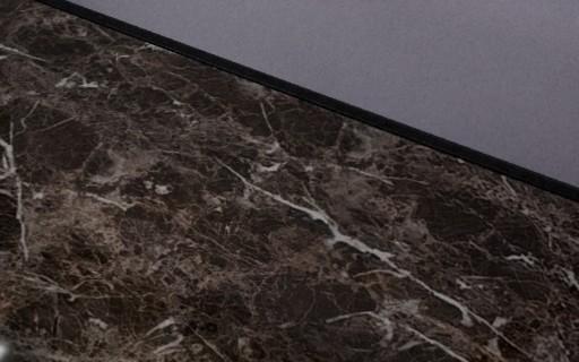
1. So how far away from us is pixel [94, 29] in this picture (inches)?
22.1 inches.
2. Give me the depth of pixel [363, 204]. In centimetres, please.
46.4 centimetres, roughly.
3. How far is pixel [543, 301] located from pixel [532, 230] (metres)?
Just about 0.074 metres.
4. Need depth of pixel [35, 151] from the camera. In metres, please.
0.458 metres.
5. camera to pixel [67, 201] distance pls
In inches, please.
Around 17.0 inches.
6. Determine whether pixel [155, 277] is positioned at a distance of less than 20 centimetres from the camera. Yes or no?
no
